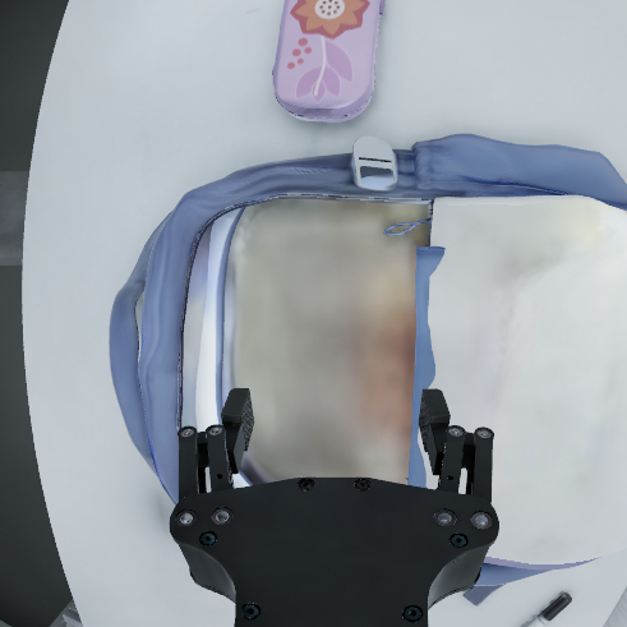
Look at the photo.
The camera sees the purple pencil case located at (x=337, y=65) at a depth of 0.29 m.
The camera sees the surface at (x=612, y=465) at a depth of 0.22 m.
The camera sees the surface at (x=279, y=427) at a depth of 0.37 m.
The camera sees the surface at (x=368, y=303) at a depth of 0.34 m.
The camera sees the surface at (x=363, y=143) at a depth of 0.30 m.
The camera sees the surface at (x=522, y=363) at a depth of 0.25 m.
